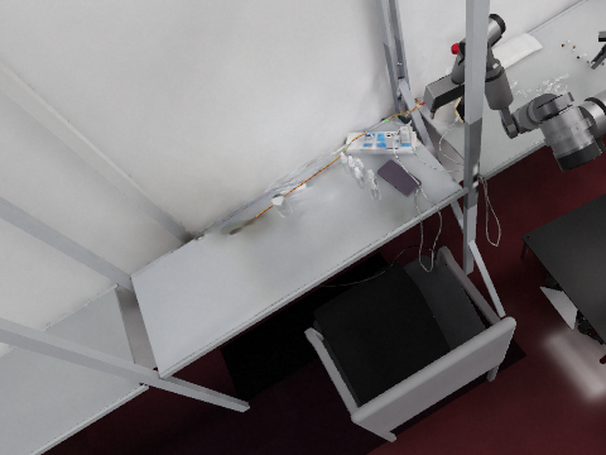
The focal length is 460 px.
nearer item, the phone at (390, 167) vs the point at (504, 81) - The point at (504, 81).
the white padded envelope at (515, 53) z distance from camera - 1.6 metres.
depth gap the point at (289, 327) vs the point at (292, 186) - 0.5 metres.
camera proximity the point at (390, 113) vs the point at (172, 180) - The point at (172, 180).
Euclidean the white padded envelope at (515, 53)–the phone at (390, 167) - 0.6 metres.
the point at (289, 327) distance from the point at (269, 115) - 1.1 metres.
